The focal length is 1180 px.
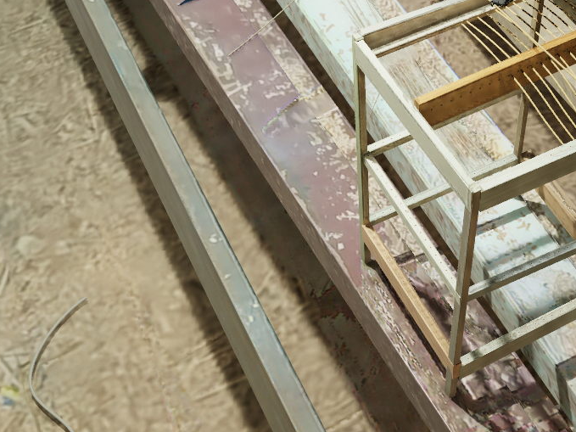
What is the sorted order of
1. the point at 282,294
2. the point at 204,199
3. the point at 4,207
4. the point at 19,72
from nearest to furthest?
the point at 204,199, the point at 282,294, the point at 4,207, the point at 19,72

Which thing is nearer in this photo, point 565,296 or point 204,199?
point 565,296

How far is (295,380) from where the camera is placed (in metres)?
1.325

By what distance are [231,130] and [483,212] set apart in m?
0.825

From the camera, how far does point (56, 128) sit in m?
2.290

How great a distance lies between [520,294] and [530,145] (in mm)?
750

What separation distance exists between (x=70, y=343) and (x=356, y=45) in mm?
1070

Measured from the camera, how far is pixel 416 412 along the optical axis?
179.1 centimetres

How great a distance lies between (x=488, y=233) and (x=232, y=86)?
0.405m

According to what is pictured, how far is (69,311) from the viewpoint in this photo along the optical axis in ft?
6.661

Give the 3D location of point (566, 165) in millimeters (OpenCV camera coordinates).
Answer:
(241, -44, 1008)

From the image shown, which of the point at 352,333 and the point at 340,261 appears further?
the point at 352,333

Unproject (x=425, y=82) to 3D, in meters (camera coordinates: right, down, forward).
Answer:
(0.183, -0.177, 1.563)

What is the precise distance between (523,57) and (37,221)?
1299 mm

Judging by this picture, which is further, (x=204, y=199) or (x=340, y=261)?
(x=204, y=199)

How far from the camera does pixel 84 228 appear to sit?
7.015 feet

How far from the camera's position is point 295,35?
7.293ft

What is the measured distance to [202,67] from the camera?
162.6 cm

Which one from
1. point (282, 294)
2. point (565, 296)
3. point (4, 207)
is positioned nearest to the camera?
point (565, 296)

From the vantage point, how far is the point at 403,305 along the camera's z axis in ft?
4.372

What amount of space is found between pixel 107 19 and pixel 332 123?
0.406m

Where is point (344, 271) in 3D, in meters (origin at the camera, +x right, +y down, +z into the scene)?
(0.066, 0.064, 1.367)

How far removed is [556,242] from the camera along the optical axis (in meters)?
1.385
